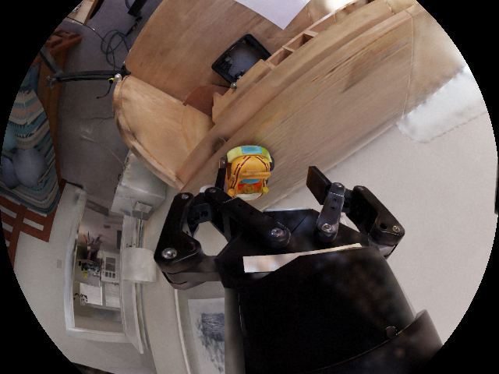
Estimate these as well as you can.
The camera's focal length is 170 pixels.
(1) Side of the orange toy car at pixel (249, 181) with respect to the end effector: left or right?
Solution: left
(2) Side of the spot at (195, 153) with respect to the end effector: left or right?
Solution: left
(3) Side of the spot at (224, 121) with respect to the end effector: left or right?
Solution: left
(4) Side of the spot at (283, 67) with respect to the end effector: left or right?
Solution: right
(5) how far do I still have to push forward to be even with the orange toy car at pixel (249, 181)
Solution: 9.0 cm
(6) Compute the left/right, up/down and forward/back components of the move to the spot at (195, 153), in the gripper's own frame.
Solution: left 12.1 cm, down 4.4 cm and forward 19.8 cm
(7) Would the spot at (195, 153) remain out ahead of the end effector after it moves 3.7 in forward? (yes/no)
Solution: yes
